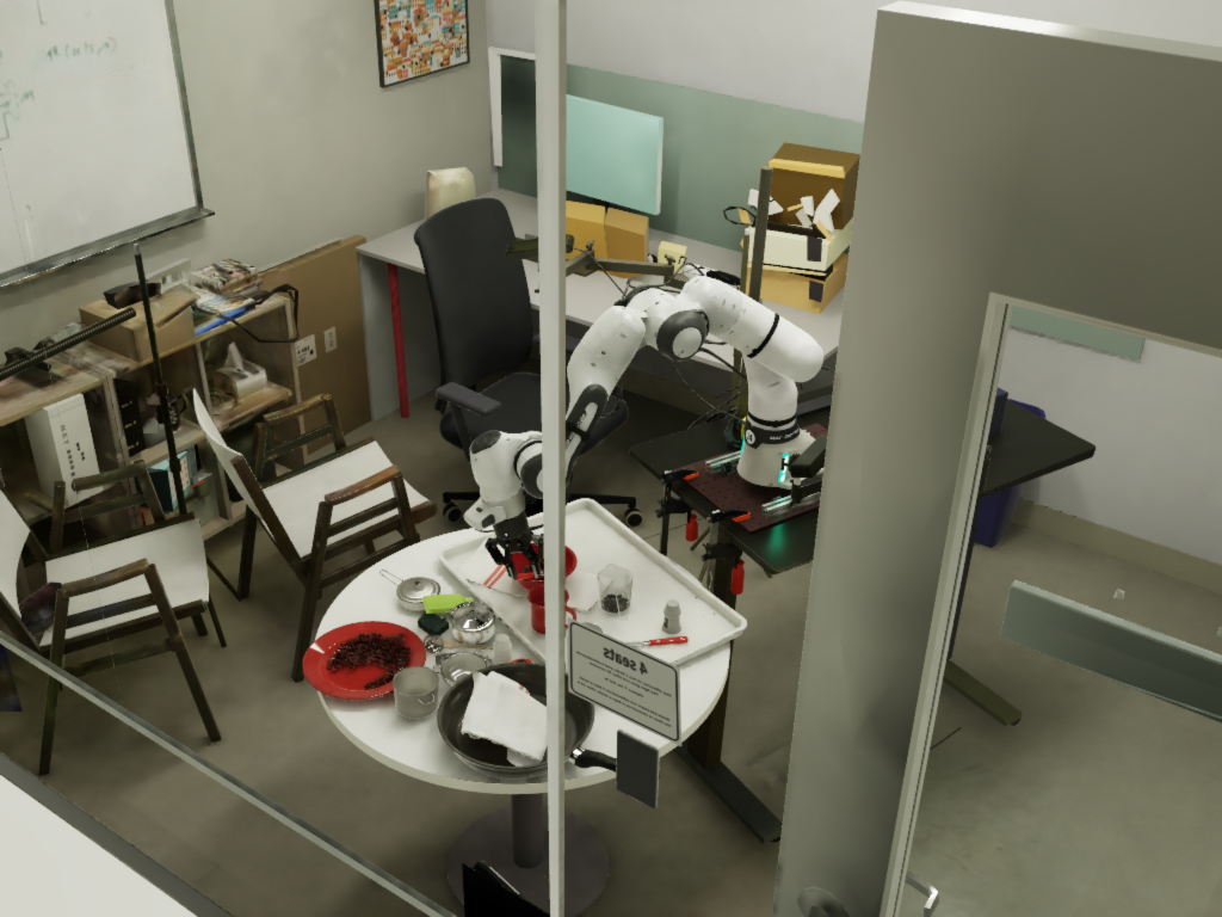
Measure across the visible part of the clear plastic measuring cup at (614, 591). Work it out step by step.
Real size ~ 11.8 cm
Edge pixels: (614, 563), (614, 614)
Size in the image = 614 - 563 = 51 px
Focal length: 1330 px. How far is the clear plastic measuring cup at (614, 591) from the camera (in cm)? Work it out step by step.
Depth = focal length * real size / size in the image = 1330 * 11.8 / 51 = 307.7 cm
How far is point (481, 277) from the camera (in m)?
4.317
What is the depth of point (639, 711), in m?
1.901
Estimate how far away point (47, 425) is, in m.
3.682
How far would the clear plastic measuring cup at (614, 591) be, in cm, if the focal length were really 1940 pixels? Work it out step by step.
Depth = focal length * real size / size in the image = 1940 * 11.8 / 51 = 448.9 cm
